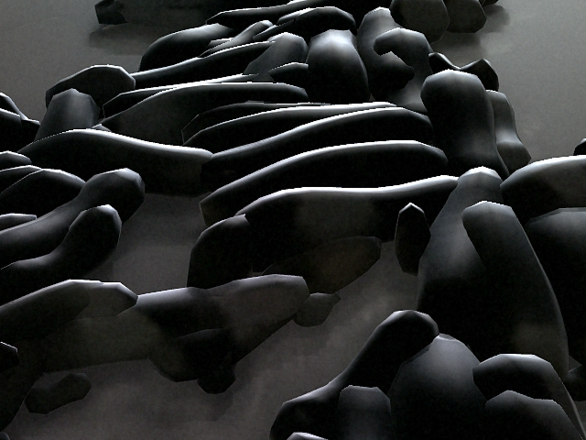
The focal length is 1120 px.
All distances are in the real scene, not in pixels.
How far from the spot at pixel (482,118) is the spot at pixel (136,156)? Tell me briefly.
That's roughly 9.5 centimetres.

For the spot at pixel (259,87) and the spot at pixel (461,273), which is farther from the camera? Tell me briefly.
I think the spot at pixel (259,87).

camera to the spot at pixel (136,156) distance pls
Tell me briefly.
The camera is 30.5 centimetres from the spot at pixel (136,156).

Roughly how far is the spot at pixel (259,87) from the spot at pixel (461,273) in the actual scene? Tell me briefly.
They're about 11.4 centimetres apart.

